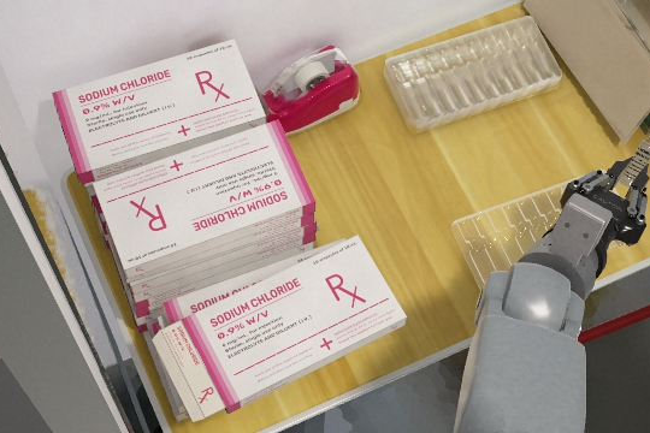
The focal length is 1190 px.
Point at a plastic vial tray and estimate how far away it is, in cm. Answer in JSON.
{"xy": [471, 61], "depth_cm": 150.9}
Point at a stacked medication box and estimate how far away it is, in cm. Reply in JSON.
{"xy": [146, 199], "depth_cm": 123.5}
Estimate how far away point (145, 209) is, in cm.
122.9
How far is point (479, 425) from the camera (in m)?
0.928
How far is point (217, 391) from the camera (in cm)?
119.8
